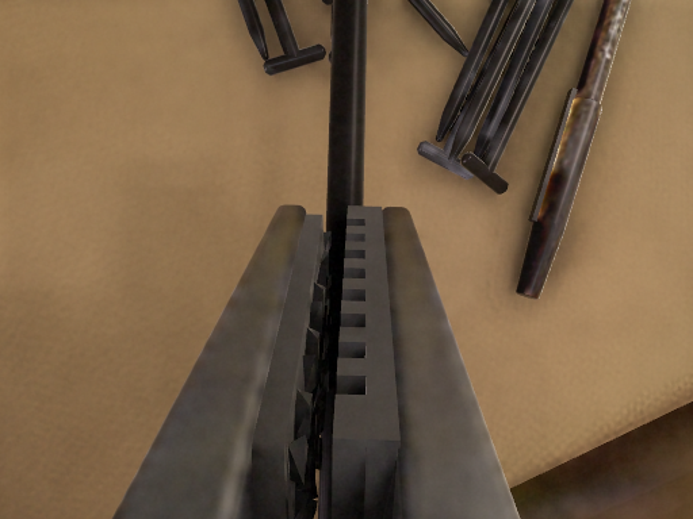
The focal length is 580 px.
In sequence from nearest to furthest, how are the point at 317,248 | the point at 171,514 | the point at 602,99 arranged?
the point at 171,514 < the point at 317,248 < the point at 602,99

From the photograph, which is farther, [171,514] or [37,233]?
[37,233]

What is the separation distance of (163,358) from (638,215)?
0.514 feet

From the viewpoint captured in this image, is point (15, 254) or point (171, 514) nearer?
point (171, 514)

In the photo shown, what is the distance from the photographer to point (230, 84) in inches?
6.99

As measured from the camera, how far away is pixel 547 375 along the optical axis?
184mm

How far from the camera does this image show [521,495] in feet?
0.679

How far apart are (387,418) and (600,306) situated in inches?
6.71

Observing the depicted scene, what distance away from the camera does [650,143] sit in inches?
7.53

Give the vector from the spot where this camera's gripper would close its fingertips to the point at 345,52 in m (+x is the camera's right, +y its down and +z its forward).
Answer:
(0.000, -0.031, 0.002)

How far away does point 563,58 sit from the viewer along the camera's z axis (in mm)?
190

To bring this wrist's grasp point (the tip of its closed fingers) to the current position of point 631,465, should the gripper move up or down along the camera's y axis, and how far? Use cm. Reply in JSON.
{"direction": "down", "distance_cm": 6.5}

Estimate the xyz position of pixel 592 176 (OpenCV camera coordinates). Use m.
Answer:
(0.080, -0.027, 0.189)

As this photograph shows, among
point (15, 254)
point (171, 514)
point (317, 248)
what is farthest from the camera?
point (15, 254)

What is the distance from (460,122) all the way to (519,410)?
0.092 m

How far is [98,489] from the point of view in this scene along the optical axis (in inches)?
6.61

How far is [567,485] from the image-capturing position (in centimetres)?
19.9

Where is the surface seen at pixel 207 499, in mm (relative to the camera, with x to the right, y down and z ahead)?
(-7, 13, 30)

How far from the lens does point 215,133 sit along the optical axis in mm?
176

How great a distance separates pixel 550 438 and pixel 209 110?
0.483ft

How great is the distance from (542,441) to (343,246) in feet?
0.453

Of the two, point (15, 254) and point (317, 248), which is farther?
point (15, 254)

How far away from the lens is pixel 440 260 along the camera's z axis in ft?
0.597

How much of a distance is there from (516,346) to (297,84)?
0.107 meters

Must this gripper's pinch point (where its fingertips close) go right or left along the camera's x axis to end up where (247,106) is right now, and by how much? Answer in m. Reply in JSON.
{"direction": "left", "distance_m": 0.030}

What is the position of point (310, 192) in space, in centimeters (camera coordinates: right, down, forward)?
(-1.1, -2.1, 17.9)

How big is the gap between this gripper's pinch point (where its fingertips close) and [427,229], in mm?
112
